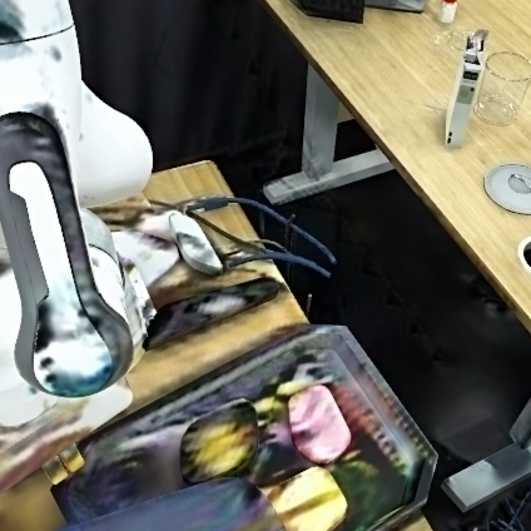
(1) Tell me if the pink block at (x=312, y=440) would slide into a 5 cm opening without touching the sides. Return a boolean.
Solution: False
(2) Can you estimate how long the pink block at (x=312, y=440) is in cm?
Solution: Roughly 10.8 cm at its longest.
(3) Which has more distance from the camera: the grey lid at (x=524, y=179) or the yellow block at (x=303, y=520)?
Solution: It's the grey lid.
